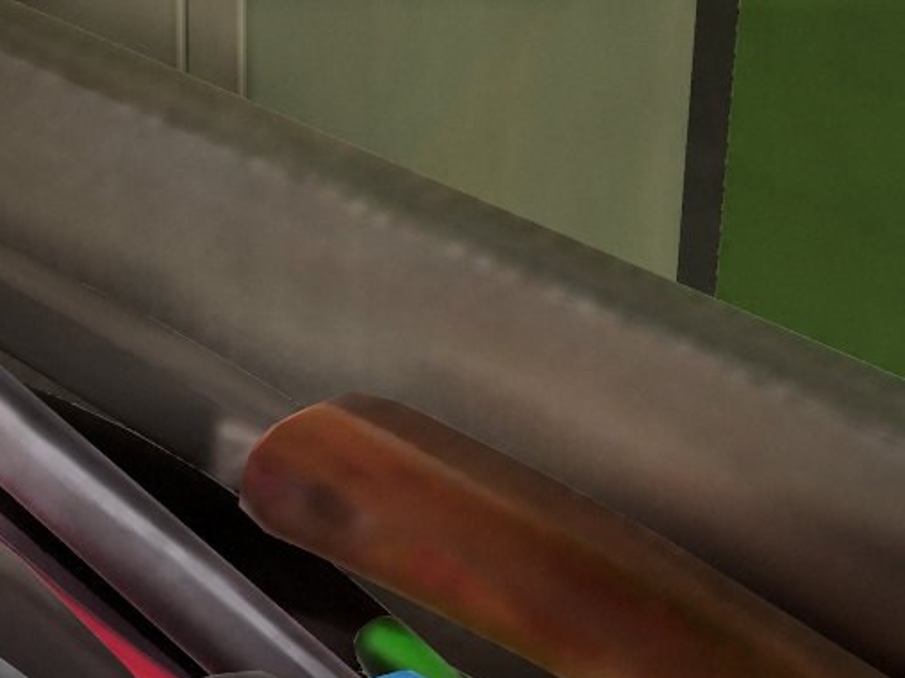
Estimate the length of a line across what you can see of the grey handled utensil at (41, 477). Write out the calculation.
Physical span ≈ 1.4 cm
Opposite edges: (20, 503), (80, 433)
Span in pixels = √((80 - 20)² + (503 - 433)²) = 92 px
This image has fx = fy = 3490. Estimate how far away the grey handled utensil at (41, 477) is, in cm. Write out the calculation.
Distance from the camera = focal length · physical span / span in pixels = 3490 · 1.4 / 92 = 53.1 cm
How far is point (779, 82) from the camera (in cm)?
67.2
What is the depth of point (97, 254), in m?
0.570
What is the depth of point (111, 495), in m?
0.505
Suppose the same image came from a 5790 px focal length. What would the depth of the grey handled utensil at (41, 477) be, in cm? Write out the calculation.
Distance from the camera = focal length · physical span / span in pixels = 5790 · 1.4 / 92 = 88.1 cm
